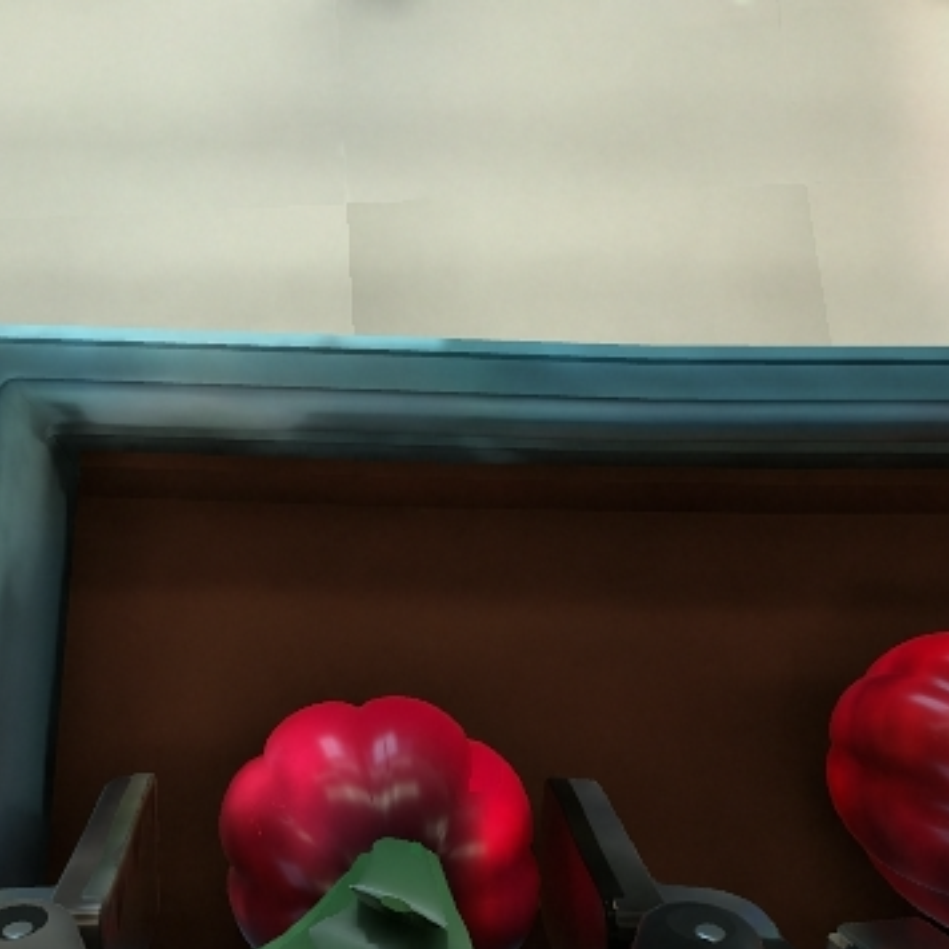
L/R offset from the fingertips to the spot at pixel (209, 449) = 0.9 in left.
L/R offset from the fingertips to the spot at pixel (865, 401) = 3.0 in right.
fingertip approach distance the spot at pixel (865, 401) = 0.4 in.
the spot at pixel (209, 449) offset from the fingertips along pointing direction = 1.3 in.
